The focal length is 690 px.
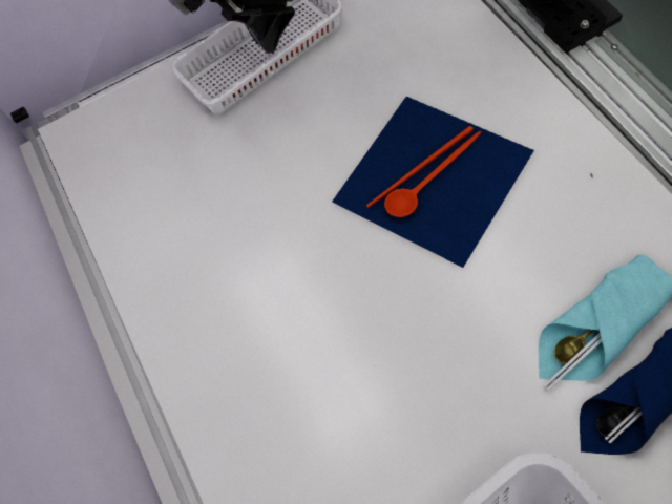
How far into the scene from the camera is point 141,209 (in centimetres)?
97.8

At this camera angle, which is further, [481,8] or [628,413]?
[481,8]

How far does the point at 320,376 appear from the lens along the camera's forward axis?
0.84 meters

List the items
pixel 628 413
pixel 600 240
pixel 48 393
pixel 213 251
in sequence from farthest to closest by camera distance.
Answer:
pixel 213 251, pixel 600 240, pixel 628 413, pixel 48 393

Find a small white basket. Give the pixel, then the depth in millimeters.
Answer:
[193, 85], 1054 millimeters

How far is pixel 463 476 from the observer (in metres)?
0.77

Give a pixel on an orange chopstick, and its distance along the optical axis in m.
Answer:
[436,154], 0.944 m

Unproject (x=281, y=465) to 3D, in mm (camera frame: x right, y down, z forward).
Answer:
(-63, 248, 801)

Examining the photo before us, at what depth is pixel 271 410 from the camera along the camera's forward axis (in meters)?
0.83

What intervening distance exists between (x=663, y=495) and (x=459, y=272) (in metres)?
0.33

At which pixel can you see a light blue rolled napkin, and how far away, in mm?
(620, 314), 796 mm

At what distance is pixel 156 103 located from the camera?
3.473 ft

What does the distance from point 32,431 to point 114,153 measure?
538 millimetres

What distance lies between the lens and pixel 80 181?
3.325 ft

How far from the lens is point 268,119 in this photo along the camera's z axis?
3.342 feet

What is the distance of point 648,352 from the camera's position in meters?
0.80

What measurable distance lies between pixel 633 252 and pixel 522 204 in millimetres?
148

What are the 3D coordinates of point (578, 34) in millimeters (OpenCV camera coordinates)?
(344, -309, 981)

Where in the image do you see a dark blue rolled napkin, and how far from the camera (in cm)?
(644,403), 75.1 cm

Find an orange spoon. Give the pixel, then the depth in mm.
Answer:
(404, 201), 924 mm

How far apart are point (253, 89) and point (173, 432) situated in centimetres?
51.4

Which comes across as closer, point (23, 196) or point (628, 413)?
point (628, 413)
